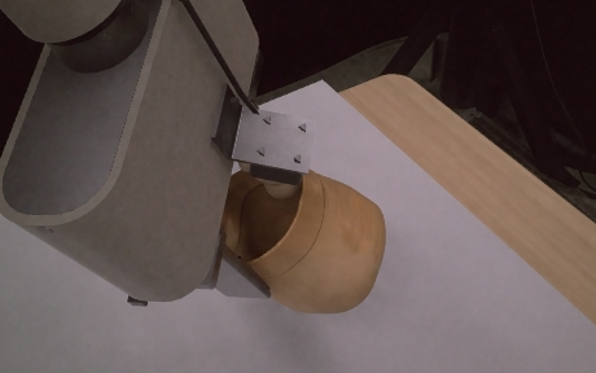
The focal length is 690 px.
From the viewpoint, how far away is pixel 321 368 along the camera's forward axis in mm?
468

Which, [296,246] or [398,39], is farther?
[398,39]

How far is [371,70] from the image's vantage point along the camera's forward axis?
6.258 feet

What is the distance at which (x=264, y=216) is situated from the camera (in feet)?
1.40

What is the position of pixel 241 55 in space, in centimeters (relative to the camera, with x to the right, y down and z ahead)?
(-2.6, -6.0, 31.8)

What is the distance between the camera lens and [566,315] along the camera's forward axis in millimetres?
497

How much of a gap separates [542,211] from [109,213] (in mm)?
468

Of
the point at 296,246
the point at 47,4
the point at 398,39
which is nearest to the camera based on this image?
the point at 47,4

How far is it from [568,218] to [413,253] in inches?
6.15

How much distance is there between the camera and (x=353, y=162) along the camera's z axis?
615mm

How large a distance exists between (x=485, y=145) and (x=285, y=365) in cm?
31.6

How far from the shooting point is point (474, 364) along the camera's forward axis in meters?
0.47

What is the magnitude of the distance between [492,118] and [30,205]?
165.1cm

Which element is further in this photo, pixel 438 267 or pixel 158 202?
pixel 438 267

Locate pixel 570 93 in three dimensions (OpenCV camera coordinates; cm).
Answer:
(60.1, -20.4, 151.1)

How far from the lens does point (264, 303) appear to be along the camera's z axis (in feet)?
1.66

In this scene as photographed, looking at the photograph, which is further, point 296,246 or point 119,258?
point 296,246

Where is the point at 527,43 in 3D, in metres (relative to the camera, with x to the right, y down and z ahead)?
(0.537, -0.334, 1.603)

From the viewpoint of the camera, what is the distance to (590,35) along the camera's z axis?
140.7 cm

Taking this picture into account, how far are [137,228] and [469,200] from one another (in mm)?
428

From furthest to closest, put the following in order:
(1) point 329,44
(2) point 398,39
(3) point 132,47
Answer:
(2) point 398,39
(1) point 329,44
(3) point 132,47

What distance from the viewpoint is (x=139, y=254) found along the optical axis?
247mm

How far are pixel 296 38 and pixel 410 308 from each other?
1.35 m
